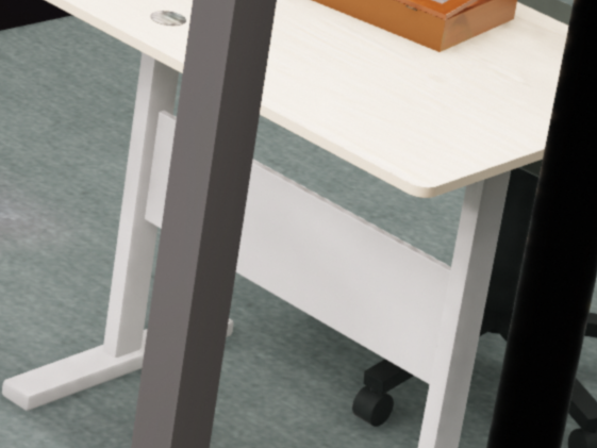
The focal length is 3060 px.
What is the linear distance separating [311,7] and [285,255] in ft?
1.184

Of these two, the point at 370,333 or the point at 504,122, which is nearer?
the point at 504,122

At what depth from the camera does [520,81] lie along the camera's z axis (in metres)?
4.177

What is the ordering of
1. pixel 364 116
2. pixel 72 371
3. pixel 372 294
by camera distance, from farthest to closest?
1. pixel 72 371
2. pixel 372 294
3. pixel 364 116

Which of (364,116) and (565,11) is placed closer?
(364,116)

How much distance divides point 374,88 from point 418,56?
0.473 ft

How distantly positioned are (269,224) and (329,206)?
0.127m

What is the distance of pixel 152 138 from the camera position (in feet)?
14.815

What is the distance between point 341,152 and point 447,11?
392 millimetres

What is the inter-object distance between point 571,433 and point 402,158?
886mm

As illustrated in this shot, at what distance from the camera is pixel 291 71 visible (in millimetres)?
4095

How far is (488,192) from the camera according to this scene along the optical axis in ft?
13.373

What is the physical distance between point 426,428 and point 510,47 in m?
0.543

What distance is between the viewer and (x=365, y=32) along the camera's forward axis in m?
4.254

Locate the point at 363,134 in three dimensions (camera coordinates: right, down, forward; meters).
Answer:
(0.084, -0.115, 3.947)

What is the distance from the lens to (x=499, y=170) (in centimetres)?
393.2

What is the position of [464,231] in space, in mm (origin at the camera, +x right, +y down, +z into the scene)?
(222, 10, 4104)

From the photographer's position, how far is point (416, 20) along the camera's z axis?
4.232m

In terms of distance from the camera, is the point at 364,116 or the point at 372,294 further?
the point at 372,294

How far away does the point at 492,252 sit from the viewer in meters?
4.143

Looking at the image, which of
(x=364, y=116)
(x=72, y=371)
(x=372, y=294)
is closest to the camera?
(x=364, y=116)

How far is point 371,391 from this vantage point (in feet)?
15.210

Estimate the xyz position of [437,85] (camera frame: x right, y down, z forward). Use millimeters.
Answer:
(188, -186, 4124)
